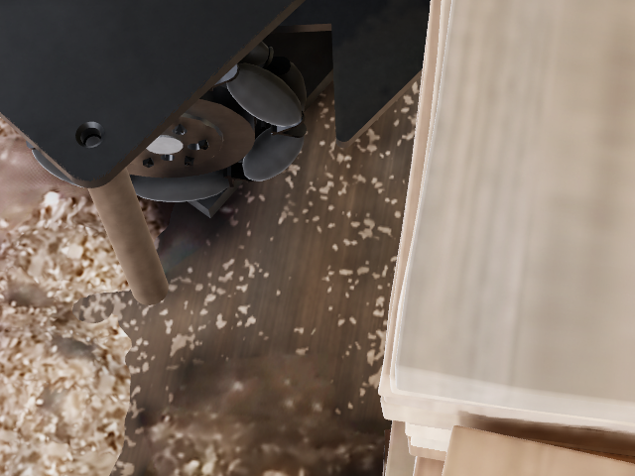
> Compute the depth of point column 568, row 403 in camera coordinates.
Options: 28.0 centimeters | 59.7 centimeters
28.0 centimeters
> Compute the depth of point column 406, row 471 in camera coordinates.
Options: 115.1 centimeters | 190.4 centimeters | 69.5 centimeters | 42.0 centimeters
42.0 centimeters
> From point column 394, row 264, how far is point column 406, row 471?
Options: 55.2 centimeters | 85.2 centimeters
55.2 centimeters
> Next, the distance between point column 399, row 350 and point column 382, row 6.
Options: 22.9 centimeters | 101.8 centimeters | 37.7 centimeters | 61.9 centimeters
61.9 centimeters
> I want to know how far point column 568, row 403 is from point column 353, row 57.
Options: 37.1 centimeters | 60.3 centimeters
60.3 centimeters
